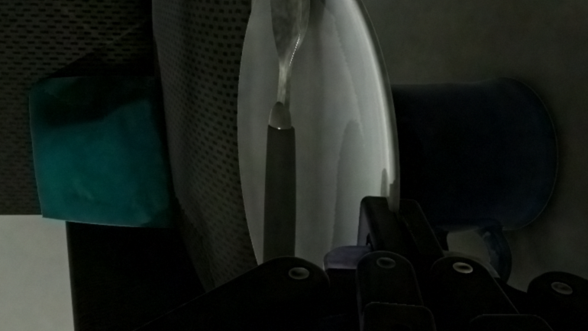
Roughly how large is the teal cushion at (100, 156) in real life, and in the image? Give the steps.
Actual size ≈ 24.4 cm
Endpoints: (93, 76), (107, 224)
Apparent size = √((107 - 93)² + (224 - 76)²) = 149 px
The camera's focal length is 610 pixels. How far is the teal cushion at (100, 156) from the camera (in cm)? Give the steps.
Distance = focal length · actual size / apparent size = 610 · 24.4 / 149 = 99.9 cm
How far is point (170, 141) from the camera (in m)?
0.94
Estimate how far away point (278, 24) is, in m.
0.21
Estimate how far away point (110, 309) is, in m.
0.91
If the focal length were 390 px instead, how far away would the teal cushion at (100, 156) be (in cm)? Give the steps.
Distance = focal length · actual size / apparent size = 390 · 24.4 / 149 = 63.9 cm
